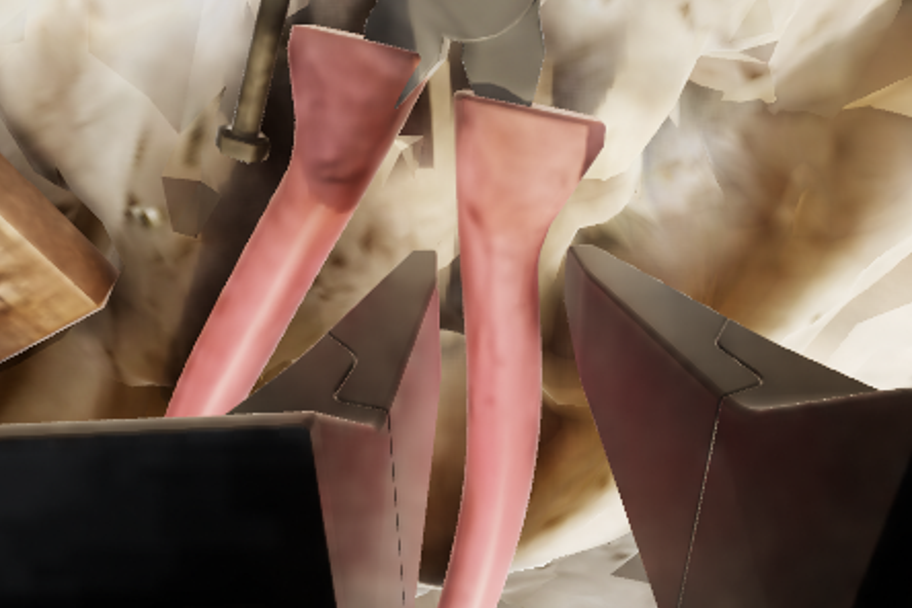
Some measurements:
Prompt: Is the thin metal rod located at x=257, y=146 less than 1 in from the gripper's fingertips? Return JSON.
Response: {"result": false}

